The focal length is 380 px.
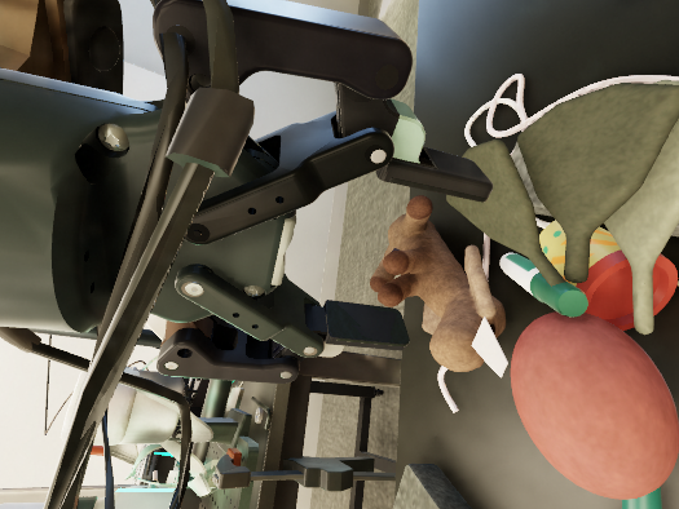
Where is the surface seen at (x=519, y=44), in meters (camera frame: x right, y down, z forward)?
(0.173, -0.203, 0.346)

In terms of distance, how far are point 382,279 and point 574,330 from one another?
231mm

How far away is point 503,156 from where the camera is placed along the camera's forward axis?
0.200 m

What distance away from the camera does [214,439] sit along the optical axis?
0.548 m

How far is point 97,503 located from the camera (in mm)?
540

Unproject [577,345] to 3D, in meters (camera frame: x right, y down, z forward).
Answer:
(0.104, 0.039, 0.163)

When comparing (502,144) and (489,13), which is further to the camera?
(489,13)

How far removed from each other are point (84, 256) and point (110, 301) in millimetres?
39

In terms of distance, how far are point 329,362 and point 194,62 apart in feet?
1.694

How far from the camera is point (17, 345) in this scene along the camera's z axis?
6.08 inches

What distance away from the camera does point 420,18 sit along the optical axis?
565mm

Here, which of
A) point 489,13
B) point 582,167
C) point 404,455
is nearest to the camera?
point 582,167

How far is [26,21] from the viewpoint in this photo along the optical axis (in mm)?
134

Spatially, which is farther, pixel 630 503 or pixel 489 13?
pixel 489 13

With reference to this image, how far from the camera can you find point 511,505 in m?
0.259

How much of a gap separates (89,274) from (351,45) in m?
0.092

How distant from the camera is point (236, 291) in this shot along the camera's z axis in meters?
0.136
